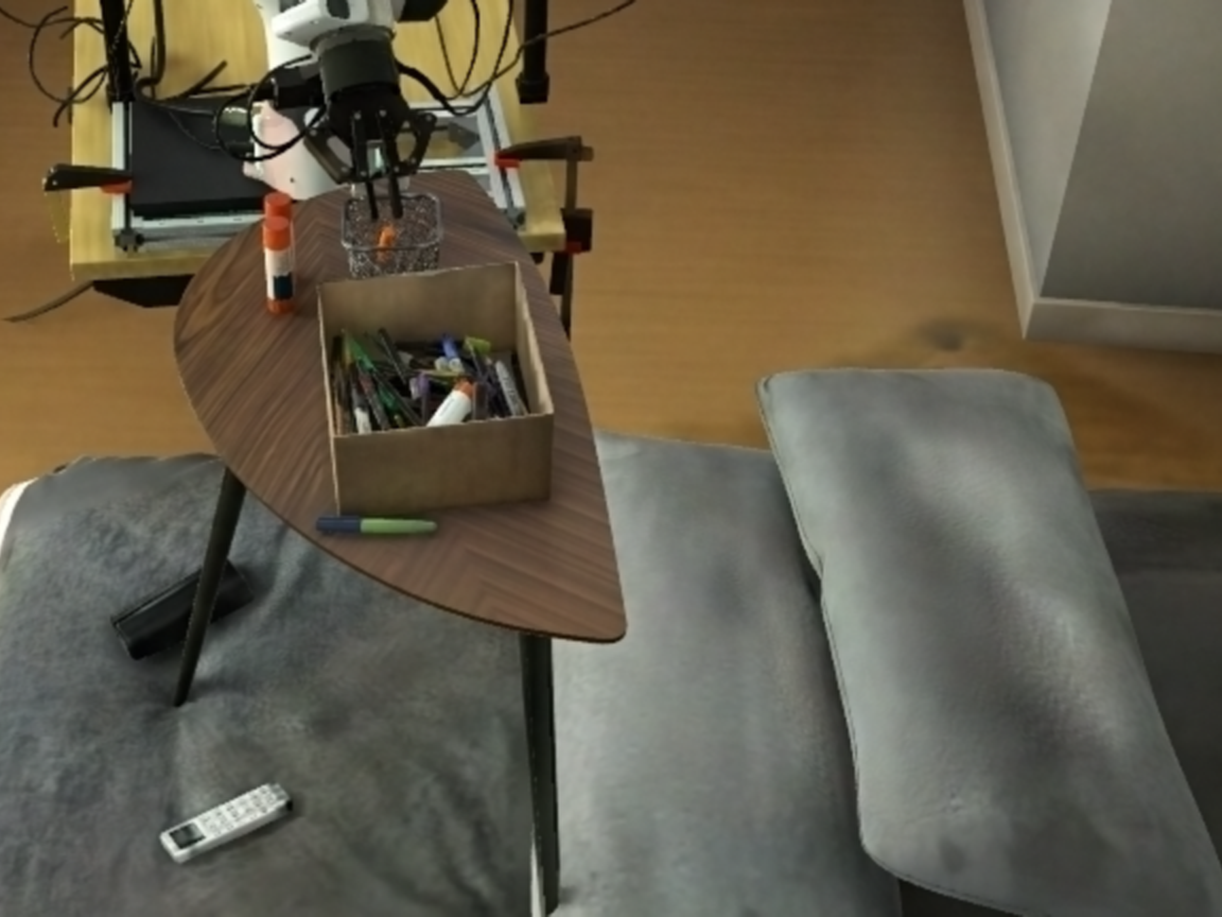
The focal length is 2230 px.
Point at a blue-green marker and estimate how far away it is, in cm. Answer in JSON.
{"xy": [361, 527], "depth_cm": 203.2}
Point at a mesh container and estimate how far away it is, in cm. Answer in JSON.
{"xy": [431, 247], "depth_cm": 219.3}
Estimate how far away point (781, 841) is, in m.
2.20
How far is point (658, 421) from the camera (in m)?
3.67
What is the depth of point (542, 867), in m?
2.15
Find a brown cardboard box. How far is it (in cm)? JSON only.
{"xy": [359, 459], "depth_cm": 200.3}
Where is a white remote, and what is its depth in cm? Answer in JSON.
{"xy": [245, 814], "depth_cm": 239.2}
